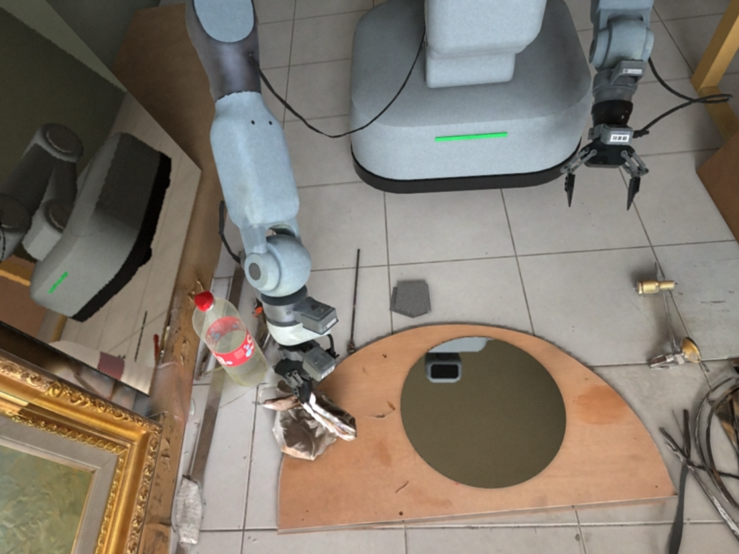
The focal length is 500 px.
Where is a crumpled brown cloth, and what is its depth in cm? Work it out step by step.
Location: (301, 422)
Endpoints: (281, 451), (328, 396)
Apparent size = sqrt((328 - 281)^2 + (451 - 396)^2) = 72 px
Physical size: about 14.9 cm
Distance from the camera = focal length * physical size / apparent size = 500 * 14.9 / 72 = 103.5 cm
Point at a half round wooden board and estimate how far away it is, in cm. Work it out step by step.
Location: (367, 470)
Endpoints: (461, 324), (478, 513)
Apparent size = sqrt((478 - 461)^2 + (513 - 324)^2) = 190 px
Physical size: about 39.7 cm
Distance from the camera = focal length * physical size / apparent size = 500 * 39.7 / 190 = 104.5 cm
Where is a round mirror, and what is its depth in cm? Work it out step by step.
Location: (457, 401)
Endpoints: (407, 375), (558, 450)
Apparent size = sqrt((558 - 407)^2 + (450 - 375)^2) = 169 px
Physical size: about 32.2 cm
Distance from the camera = focal length * physical size / apparent size = 500 * 32.2 / 169 = 95.3 cm
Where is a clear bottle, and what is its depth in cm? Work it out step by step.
Location: (237, 361)
Endpoints: (213, 353), (249, 332)
Apparent size = sqrt((249 - 213)^2 + (353 - 332)^2) = 42 px
Physical size: about 8.1 cm
Distance from the camera = focal length * physical size / apparent size = 500 * 8.1 / 42 = 96.4 cm
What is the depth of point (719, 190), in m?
1.200
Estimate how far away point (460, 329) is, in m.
1.115
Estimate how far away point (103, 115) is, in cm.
106.8
